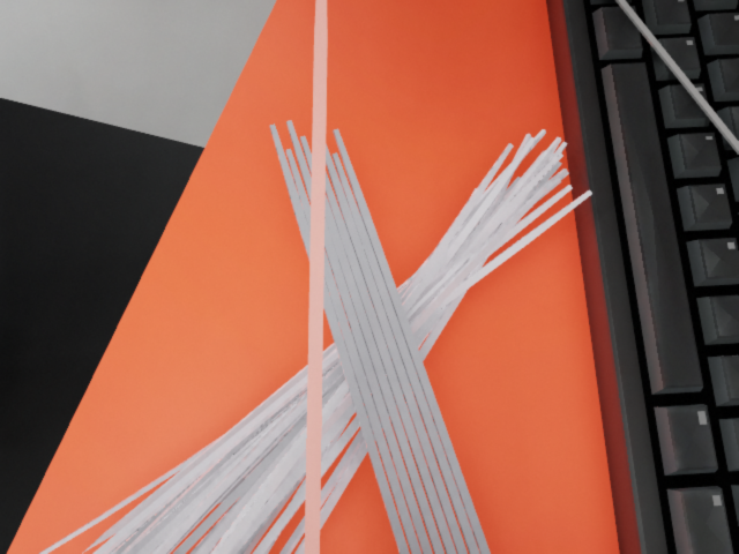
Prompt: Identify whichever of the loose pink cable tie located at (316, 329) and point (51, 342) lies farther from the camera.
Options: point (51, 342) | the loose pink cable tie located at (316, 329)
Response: point (51, 342)

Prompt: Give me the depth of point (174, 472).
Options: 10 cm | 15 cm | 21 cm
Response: 21 cm

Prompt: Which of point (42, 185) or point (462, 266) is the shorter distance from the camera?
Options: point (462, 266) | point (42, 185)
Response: point (462, 266)

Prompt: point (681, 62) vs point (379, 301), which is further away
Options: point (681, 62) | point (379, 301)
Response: point (681, 62)

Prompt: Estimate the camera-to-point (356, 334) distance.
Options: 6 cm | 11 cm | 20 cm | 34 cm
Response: 20 cm

